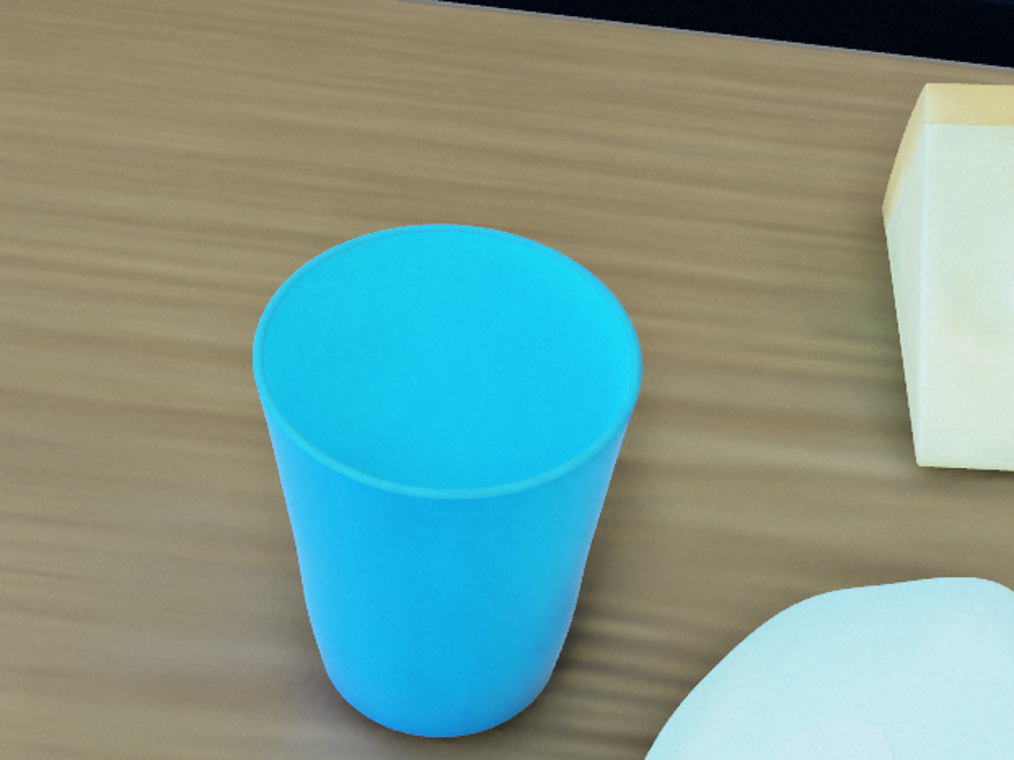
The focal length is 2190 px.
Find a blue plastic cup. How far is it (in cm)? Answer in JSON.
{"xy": [445, 529], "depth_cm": 23.7}
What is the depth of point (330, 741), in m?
0.28
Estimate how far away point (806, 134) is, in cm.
36.1
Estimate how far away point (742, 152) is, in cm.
35.7
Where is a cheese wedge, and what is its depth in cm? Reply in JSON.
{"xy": [1008, 331], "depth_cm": 31.7}
